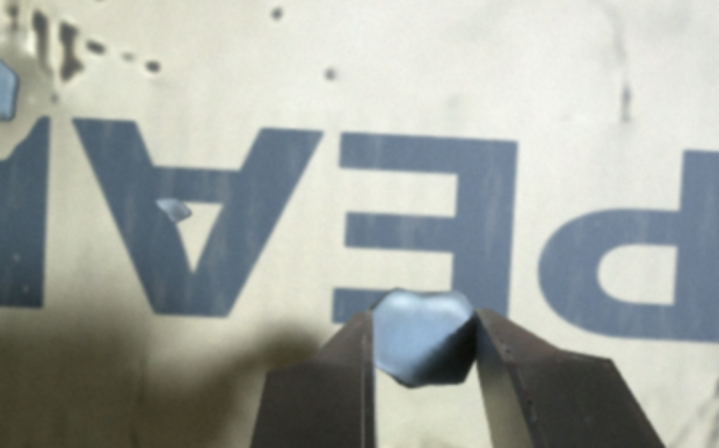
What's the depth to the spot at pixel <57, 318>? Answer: 219 millimeters
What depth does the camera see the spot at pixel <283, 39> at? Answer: 216 millimeters
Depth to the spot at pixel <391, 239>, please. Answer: 217 millimeters
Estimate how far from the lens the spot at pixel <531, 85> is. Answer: 215 millimeters
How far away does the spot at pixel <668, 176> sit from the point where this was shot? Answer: 215 millimeters
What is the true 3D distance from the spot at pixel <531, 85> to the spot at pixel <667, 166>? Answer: 39 millimeters
